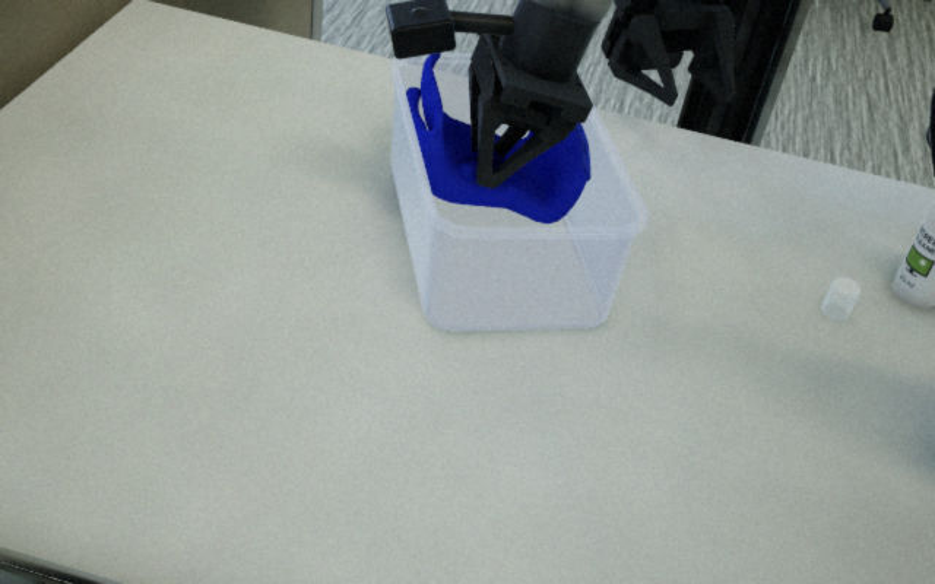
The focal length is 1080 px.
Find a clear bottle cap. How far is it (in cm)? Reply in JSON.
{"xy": [839, 308], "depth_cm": 81.5}
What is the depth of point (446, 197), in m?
0.805
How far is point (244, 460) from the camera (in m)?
0.643
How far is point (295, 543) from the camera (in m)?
0.603
